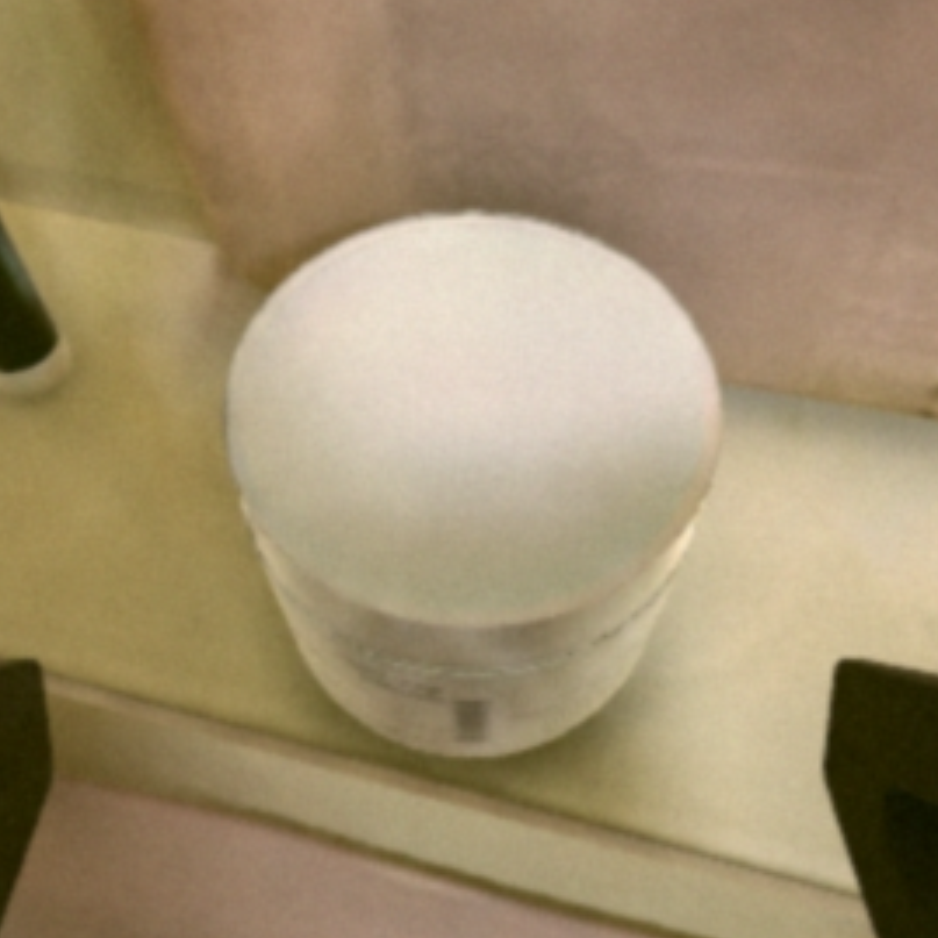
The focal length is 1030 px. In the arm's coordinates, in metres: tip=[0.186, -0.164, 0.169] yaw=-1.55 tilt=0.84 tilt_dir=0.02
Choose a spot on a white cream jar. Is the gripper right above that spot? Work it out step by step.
White cream jar: pixel (549, 695)
Going straight down, the gripper lands at: (448, 917)
Offset right in the image ~ 0.014 m
Offset up in the image ~ 0.011 m
Image right, in the arm's axes = (cos(yaw), sin(yaw)) = (cos(-1.55), sin(-1.55)) = (0.021, -1.000)
Image up, in the arm's axes = (-sin(yaw), cos(yaw)) = (1.000, 0.021)
Move = offset right * image right + offset up * image up = 0.014 * (0.021, -1.000) + 0.011 * (1.000, 0.021) = (0.011, -0.014) m
Goal = tip + move = (0.186, -0.164) + (0.011, -0.014) = (0.197, -0.178) m
Distance to move = sqrt(0.011**2 + (-0.014)**2) = 0.018 m
Lined up (within 0.02 m)? 0.018 < 0.02, so yes
